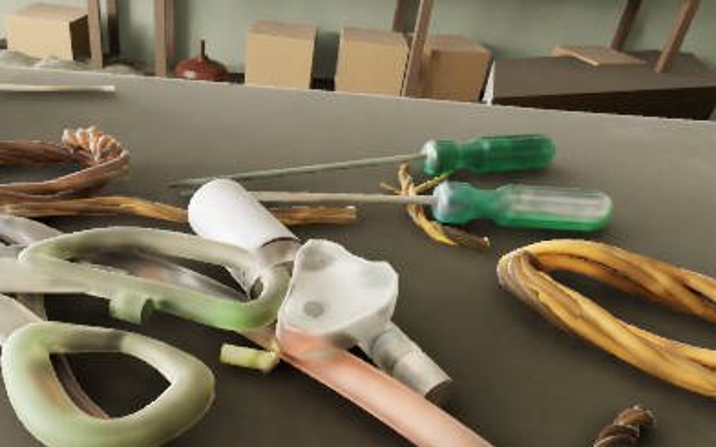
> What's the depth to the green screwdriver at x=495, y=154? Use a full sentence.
The distance from the camera to the green screwdriver at x=495, y=154 is 352 millimeters.
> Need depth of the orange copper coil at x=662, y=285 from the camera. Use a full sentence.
The z-distance from the camera to the orange copper coil at x=662, y=285 is 259 millimeters.
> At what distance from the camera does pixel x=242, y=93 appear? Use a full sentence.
The range from the camera to pixel x=242, y=93 is 426 millimeters.
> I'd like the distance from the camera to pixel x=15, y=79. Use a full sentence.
Pixel x=15, y=79 has a depth from the camera of 391 millimeters.
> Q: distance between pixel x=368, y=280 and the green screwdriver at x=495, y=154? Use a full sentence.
The distance separating pixel x=368, y=280 and the green screwdriver at x=495, y=154 is roughly 178 millimeters.
